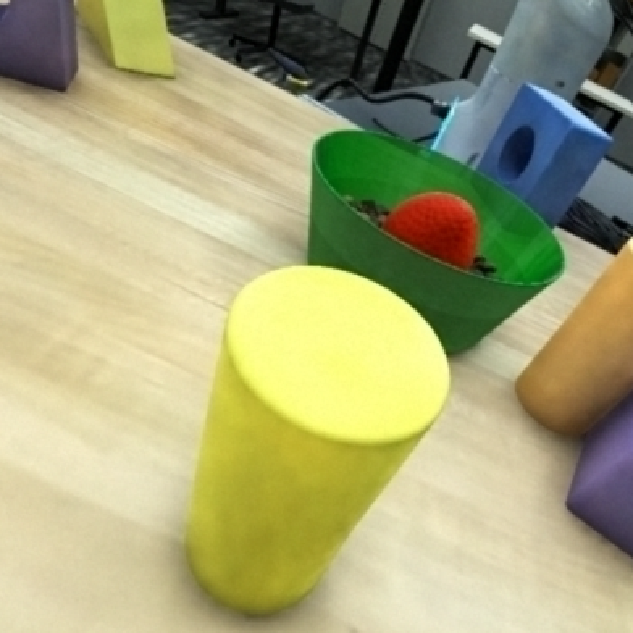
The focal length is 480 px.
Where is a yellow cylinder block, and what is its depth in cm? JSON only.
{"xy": [306, 393], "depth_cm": 6.8}
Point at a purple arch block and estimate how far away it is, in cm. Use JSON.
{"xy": [622, 473], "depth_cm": 15.9}
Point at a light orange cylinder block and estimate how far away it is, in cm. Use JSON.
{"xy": [582, 377], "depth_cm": 18.7}
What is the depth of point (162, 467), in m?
0.13
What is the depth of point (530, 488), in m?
0.18
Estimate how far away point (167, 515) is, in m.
0.12
